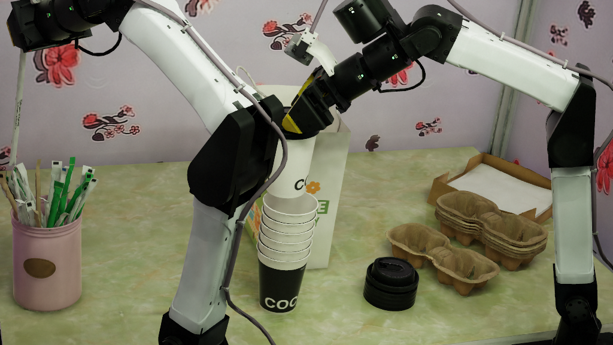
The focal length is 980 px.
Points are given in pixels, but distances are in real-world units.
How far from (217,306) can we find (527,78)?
1.740 feet

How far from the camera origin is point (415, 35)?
134.1cm

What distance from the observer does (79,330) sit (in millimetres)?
1502

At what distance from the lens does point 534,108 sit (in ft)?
7.159

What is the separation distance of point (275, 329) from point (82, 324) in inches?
11.84

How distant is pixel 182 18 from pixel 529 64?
1.625ft

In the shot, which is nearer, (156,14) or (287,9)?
(156,14)

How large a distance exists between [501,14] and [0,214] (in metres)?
1.144

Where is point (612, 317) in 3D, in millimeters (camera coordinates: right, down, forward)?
(530, 252, 1698)

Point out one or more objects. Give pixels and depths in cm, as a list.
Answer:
- stacked paper cup (307, 227): 152.6 cm
- pink cup (45, 250): 148.4 cm
- stacked cup carrier (470, 200): 191.2 cm

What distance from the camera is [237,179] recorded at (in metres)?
1.141

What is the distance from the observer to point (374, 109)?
85.23 inches

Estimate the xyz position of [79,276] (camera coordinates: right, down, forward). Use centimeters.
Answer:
(-36.1, 16.5, 155.8)

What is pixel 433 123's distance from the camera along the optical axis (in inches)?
87.96

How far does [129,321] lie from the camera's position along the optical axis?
1.536 metres

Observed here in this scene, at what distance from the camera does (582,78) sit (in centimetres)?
134.5

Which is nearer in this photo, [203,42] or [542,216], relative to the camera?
[203,42]

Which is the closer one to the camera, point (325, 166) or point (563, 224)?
point (563, 224)
